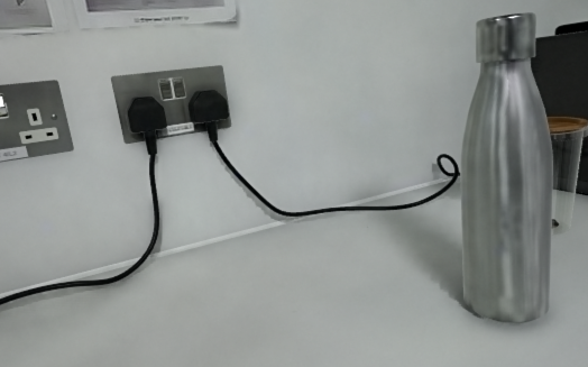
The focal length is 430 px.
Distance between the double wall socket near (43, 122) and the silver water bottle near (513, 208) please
approx. 51.4 centimeters
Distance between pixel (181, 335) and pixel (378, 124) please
approx. 47.2 centimeters
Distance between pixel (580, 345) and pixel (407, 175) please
approx. 46.4 centimeters
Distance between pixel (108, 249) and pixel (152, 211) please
approx. 7.4 centimeters
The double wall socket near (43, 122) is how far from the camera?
approx. 51.7 centimeters
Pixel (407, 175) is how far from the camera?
approx. 77.2 centimeters
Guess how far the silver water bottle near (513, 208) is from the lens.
approx. 33.3 centimeters
